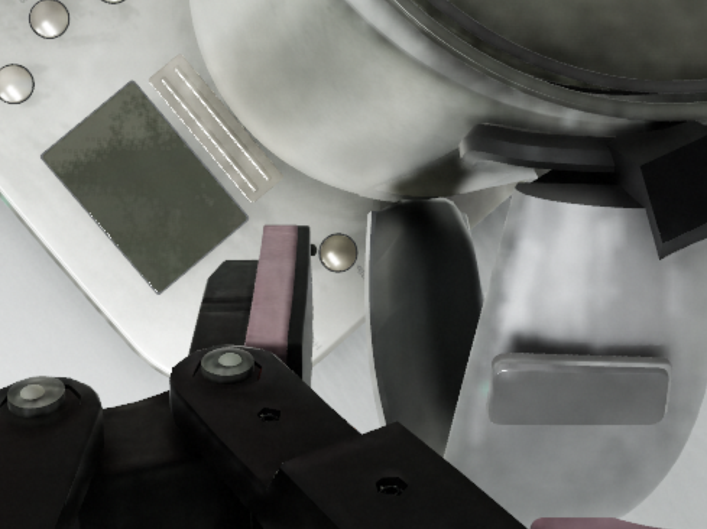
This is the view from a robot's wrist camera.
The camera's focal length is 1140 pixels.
Q1. What's the z-distance of the spot at (x=62, y=116) from the camera? Reply in plain English.
A1. It's about 377 mm away.

Q2. Compute the distance from the fingertips to the spot at (x=360, y=385). Reply in plain English.
A2. The fingertips are 252 mm from the spot at (x=360, y=385).

Q3. lateral delta fingertips to the spot at (x=62, y=116)
Reply in plain English.
A3. My estimate is 123 mm to the left.

